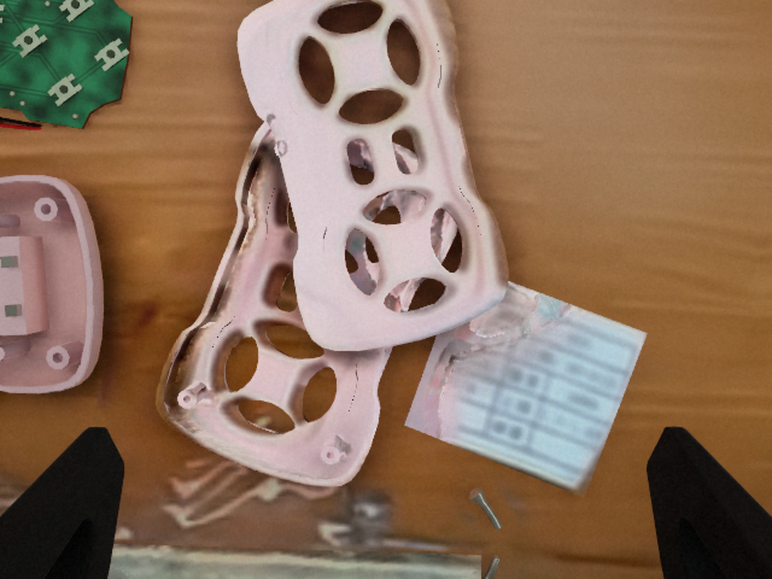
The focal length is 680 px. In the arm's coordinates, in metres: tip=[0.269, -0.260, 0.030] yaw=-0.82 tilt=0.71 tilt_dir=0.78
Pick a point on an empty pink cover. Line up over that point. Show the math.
Empty pink cover: at (331, 454)
Going straight down, the gripper lands at: (390, 383)
Error right in the picture ≈ -0.015 m
Error up in the picture ≈ -0.016 m
Picture right, in the arm's axes = (cos(yaw), sin(yaw)) = (cos(-0.82), sin(-0.82)) = (0.682, -0.731)
Picture up, in the arm's axes = (-sin(yaw), cos(yaw)) = (0.731, 0.682)
Move = error right × picture right + error up × picture up = -0.015 × (0.682, -0.731) + (-0.016) × (0.731, 0.682) = (-0.022, 0.000) m
Target = tip + move = (0.269, -0.260) + (-0.022, 0.000) = (0.247, -0.260) m
Length of the move = √((-0.022)² + 0.000²) = 0.022 m
Lined up before moving (within 0.02 m)? 0.022 ≥ 0.02, so no
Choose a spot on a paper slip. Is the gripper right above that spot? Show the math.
Paper slip: at (560, 396)
Going straight down, the gripper lands at: (390, 383)
Error right in the picture ≈ 0.045 m
Error up in the picture ≈ -0.003 m
Picture right, in the arm's axes = (cos(yaw), sin(yaw)) = (cos(-0.82), sin(-0.82)) = (0.682, -0.731)
Picture up, in the arm's axes = (-sin(yaw), cos(yaw)) = (0.731, 0.682)
Move = error right × picture right + error up × picture up = 0.045 × (0.682, -0.731) + (-0.003) × (0.731, 0.682) = (0.028, -0.035) m
Target = tip + move = (0.269, -0.260) + (0.028, -0.035) = (0.297, -0.295) m
Length of the move = √(0.028² + (-0.035)²) = 0.045 m
Lined up (within 0.02 m)? 0.045 ≥ 0.02, so no
